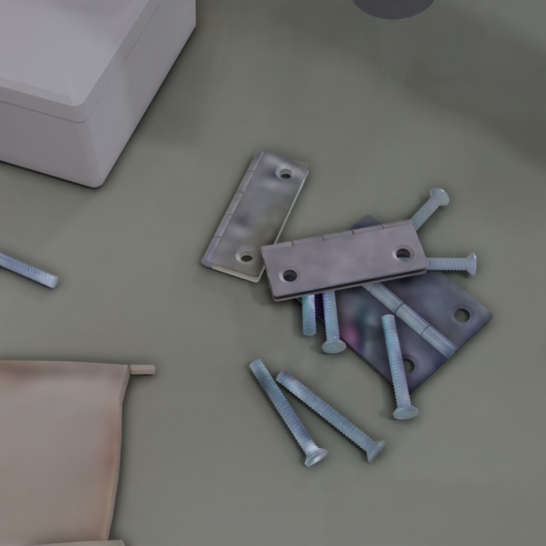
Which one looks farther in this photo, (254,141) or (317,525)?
(254,141)

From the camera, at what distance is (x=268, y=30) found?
1.104ft

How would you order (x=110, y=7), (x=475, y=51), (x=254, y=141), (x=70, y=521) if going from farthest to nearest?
(x=475, y=51)
(x=254, y=141)
(x=110, y=7)
(x=70, y=521)

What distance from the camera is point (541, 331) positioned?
0.879ft

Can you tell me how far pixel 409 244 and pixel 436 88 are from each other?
0.076 meters

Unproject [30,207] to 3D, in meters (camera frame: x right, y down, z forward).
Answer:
(-0.077, -0.021, 0.292)

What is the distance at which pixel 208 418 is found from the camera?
25.3 cm

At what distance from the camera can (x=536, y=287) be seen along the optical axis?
276mm

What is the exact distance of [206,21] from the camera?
339 millimetres

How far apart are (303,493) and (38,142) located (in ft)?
0.436

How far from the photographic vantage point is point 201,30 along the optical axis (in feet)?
1.104

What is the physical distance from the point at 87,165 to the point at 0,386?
7.5cm

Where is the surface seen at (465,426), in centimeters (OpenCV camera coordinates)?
(5.3, 4.2, 25.2)

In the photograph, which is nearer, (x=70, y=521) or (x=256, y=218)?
(x=70, y=521)

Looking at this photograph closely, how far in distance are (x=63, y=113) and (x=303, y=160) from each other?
8.1 cm

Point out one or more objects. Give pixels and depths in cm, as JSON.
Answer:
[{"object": "folded hinge", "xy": [252, 207], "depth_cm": 28.7}, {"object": "loose silver screw", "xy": [26, 270], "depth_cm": 27.5}, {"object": "silver metal hinge", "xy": [372, 258], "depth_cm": 26.8}]

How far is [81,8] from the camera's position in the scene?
27.9cm

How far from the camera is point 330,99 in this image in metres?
0.318
